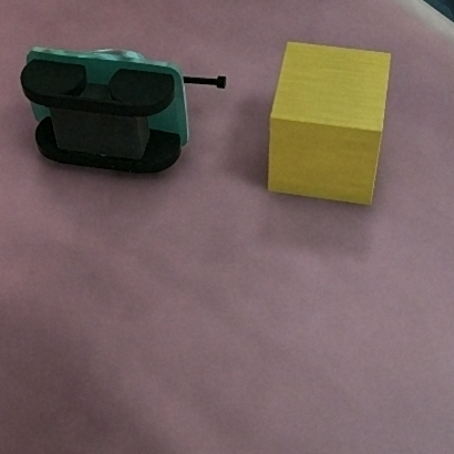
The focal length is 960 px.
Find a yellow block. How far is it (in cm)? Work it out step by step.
Location: (328, 105)
Opposite edges: (316, 196), (336, 47)
Size in the image = √((336 − 316)² + (196 − 47)²) = 150 px
Real size ≈ 4.7 cm
Distance = focal length × real size / size in the image = 960 × 4.7 / 150 = 30.1 cm
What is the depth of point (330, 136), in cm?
27.9
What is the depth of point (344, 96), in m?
0.284
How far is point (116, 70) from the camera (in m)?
0.295
